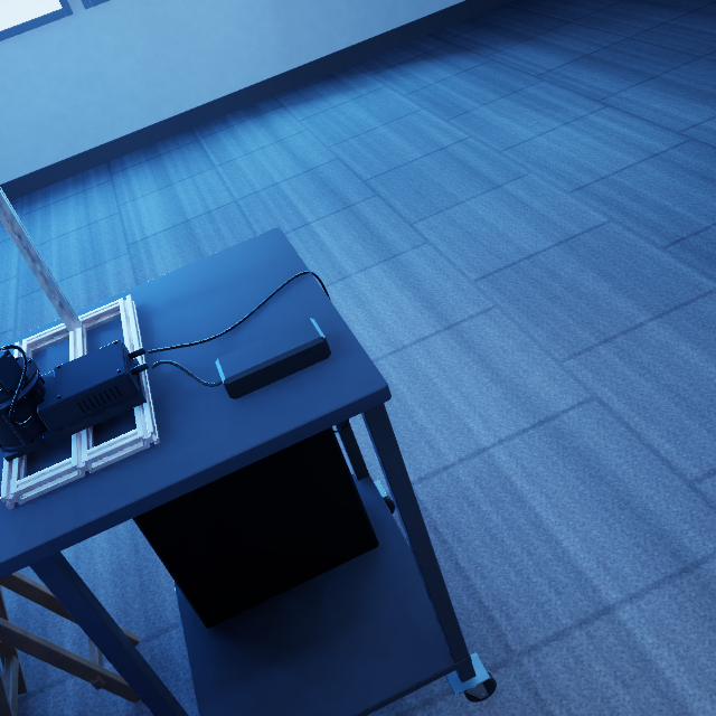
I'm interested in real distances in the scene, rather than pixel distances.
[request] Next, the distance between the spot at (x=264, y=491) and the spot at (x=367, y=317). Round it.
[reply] Roughly 4 feet.
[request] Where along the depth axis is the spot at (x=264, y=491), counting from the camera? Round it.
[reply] Roughly 4 feet.
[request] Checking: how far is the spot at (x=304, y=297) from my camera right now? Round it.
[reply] Roughly 4 feet.
